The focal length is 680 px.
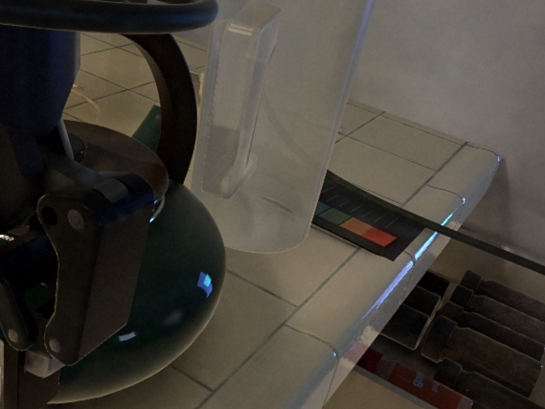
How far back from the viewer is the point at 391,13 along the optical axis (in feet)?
2.897

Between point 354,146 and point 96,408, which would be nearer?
point 96,408

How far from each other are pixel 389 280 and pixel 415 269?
6.2 centimetres

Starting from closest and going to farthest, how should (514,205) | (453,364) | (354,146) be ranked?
(453,364), (354,146), (514,205)

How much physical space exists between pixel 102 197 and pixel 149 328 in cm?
17.1

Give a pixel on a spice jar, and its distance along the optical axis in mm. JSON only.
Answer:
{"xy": [502, 408], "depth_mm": 672}

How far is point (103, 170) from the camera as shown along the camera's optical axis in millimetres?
384

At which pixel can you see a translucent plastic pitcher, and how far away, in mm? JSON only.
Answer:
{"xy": [308, 67], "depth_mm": 461}

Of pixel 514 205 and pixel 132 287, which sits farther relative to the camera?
pixel 514 205

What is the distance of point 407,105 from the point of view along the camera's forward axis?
915 millimetres

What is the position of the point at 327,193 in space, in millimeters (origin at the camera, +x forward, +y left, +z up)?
(657, -51, 10)

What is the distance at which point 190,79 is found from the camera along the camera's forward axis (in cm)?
41.0

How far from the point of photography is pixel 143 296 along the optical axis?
0.345 meters

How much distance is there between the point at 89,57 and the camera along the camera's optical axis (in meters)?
0.867

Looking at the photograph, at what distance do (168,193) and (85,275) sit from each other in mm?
225

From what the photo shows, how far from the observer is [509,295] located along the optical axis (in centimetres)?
84.7

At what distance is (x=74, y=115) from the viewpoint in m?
0.703

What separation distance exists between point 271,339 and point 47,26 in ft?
1.246

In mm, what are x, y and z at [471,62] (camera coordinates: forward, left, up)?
(857, -244, 174)
